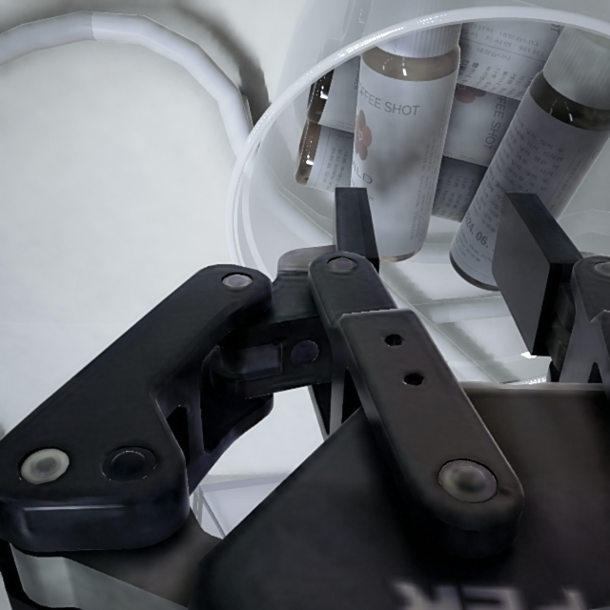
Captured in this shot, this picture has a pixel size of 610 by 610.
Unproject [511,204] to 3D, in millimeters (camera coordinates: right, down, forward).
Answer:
(46, -22, 158)

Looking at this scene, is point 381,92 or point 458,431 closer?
point 458,431

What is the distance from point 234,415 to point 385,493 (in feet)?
0.16

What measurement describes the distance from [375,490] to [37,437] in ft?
0.13

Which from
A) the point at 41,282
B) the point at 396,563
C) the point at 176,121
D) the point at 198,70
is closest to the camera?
the point at 396,563

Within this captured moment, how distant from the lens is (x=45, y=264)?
28.7cm

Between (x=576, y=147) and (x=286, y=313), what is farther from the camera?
(x=576, y=147)

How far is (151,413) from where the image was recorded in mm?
90

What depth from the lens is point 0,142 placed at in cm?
24.5

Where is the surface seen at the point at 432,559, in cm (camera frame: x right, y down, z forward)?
(1.3, 2.6, 7.3)

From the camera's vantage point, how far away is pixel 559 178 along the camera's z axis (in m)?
0.18

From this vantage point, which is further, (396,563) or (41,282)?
(41,282)

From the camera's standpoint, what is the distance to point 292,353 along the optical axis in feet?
0.41

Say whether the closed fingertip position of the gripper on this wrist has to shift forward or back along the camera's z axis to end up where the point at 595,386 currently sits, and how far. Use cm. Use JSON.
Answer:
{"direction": "back", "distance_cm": 6.8}

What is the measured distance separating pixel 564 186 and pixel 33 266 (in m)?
0.21

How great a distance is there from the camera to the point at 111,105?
0.757ft

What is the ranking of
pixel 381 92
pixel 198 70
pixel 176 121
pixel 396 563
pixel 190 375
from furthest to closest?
pixel 176 121 > pixel 198 70 > pixel 381 92 > pixel 190 375 > pixel 396 563

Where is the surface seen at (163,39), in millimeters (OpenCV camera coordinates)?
(-38, -71, 189)

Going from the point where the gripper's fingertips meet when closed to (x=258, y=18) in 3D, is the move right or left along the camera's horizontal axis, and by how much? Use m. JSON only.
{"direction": "left", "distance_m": 0.043}

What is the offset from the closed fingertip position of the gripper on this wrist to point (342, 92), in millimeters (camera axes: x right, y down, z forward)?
(-20, -39, 23)

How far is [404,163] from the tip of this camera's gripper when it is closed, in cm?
2.1

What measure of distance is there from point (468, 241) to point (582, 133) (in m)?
0.05

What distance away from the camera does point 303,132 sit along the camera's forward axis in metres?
0.23

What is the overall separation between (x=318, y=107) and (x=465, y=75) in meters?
0.04

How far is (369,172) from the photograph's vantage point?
0.19 m

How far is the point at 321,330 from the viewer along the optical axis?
123 mm
